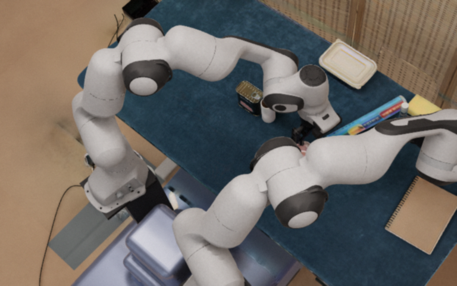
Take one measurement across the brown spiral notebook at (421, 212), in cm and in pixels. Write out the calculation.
Physical span ≈ 15.2 cm
Edge pixels: (401, 201), (446, 227)
Span in pixels = √((446 - 401)² + (227 - 201)²) = 52 px
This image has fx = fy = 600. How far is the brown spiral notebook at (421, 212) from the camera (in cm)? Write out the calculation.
Distance from the camera = focal length · physical span / span in pixels = 600 · 15.2 / 52 = 175.4 cm
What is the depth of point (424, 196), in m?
1.883
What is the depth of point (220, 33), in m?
2.270
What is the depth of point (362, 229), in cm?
186.5
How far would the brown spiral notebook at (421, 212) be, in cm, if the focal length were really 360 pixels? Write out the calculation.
Distance from the camera = focal length · physical span / span in pixels = 360 · 15.2 / 52 = 105.2 cm
